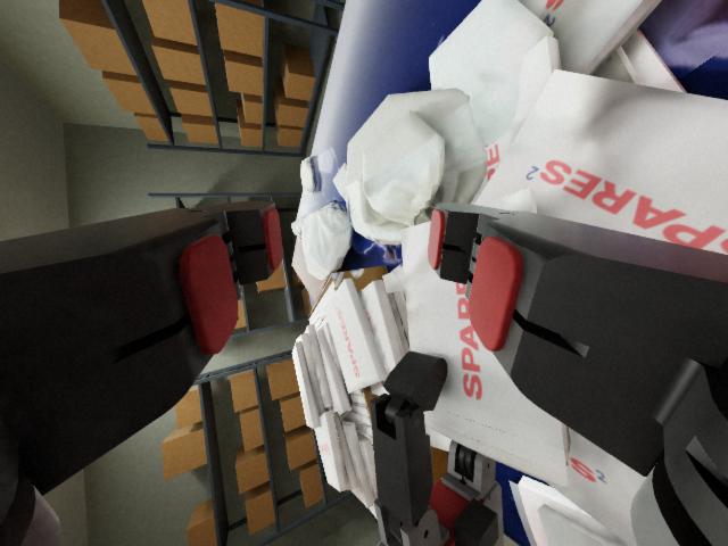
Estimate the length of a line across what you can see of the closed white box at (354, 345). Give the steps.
Actual size ≈ 19.6 cm
Opposite edges: (336, 290), (368, 385)
Apparent size = √((368 - 336)² + (385 - 290)²) = 100 px
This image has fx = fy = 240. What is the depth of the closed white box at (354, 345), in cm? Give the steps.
Depth = focal length × actual size / apparent size = 240 × 19.6 / 100 = 47.0 cm
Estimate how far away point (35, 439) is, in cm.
4.2
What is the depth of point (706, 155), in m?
0.146
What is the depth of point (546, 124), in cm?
21.0
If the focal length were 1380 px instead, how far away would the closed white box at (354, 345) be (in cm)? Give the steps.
Depth = focal length × actual size / apparent size = 1380 × 19.6 / 100 = 270.5 cm
